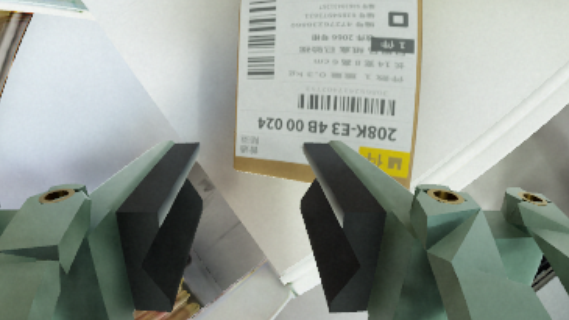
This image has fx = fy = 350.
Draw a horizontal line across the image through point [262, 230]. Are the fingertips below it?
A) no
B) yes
A) no
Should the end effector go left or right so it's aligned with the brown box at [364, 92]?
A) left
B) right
B) right
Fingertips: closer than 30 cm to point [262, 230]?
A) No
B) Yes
B) Yes
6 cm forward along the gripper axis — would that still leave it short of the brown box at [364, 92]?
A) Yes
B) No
B) No
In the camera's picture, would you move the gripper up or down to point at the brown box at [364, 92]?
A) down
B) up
B) up
